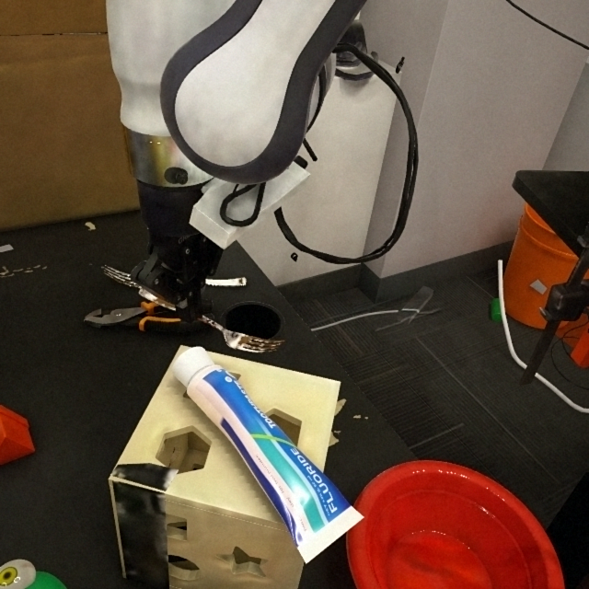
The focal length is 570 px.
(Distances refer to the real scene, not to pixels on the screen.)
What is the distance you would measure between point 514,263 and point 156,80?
1.74 m

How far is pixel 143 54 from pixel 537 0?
1.50m

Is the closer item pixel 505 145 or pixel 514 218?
pixel 505 145

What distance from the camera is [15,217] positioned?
0.83 m

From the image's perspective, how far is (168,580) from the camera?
455 mm

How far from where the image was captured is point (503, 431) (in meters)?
1.61

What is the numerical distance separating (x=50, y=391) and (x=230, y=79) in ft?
1.39

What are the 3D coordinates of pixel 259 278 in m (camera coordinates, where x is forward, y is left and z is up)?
(0.810, 0.050, 0.023)

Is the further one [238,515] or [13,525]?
[13,525]

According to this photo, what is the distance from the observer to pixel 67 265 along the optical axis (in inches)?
30.99

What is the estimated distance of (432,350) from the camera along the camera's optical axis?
1845mm

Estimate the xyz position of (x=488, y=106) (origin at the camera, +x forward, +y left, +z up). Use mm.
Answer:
(1704, -578, 562)

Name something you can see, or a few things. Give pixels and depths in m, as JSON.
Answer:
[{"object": "fork", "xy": [240, 342], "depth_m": 0.617}, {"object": "pliers", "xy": [126, 319], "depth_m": 0.697}, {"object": "toothpaste tube", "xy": [315, 515], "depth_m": 0.368}]

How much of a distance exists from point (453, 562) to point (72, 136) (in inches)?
27.78

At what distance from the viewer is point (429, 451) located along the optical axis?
1526 millimetres

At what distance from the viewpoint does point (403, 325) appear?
6.330 feet

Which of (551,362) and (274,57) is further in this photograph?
(551,362)

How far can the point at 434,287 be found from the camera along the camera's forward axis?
2121 mm
